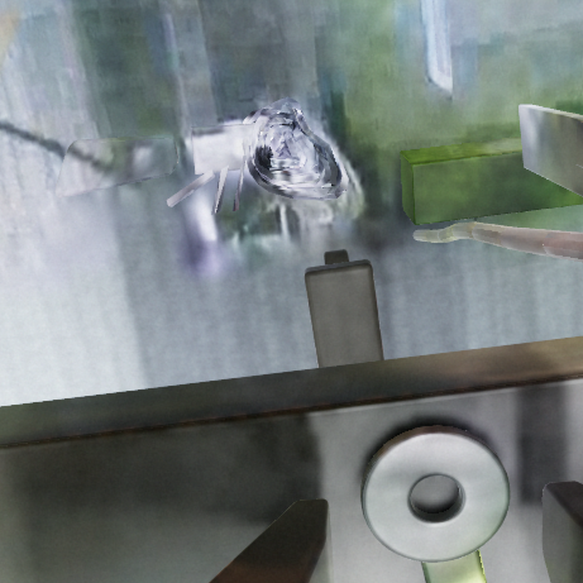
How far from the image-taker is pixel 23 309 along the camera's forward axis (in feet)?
3.245

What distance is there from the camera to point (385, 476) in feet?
0.357

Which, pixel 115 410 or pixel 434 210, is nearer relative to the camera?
pixel 115 410

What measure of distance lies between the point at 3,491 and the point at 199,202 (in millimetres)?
851

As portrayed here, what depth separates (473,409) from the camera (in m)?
0.110

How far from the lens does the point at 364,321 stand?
0.881 meters

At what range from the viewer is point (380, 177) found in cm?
94.3

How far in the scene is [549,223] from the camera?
3.122 feet

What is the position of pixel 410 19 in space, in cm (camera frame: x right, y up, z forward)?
(12.3, 27.7, 90.1)

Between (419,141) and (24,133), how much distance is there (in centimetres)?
41.3

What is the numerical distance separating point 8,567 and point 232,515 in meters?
0.031

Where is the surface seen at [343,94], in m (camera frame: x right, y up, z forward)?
(0.055, 0.205, 0.922)

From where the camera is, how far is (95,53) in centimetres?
91.8

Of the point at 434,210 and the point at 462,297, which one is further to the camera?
the point at 462,297

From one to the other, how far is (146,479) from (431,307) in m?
0.885

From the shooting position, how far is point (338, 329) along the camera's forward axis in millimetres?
884

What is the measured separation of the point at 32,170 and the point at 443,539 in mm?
902

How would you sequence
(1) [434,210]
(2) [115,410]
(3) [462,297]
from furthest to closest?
(3) [462,297] → (1) [434,210] → (2) [115,410]

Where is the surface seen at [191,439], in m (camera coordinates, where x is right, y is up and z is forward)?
(-0.013, -0.019, 0.111)

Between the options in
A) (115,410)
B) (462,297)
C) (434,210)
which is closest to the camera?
(115,410)

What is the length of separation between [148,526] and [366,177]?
2.784 ft

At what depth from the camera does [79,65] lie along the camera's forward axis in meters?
0.921
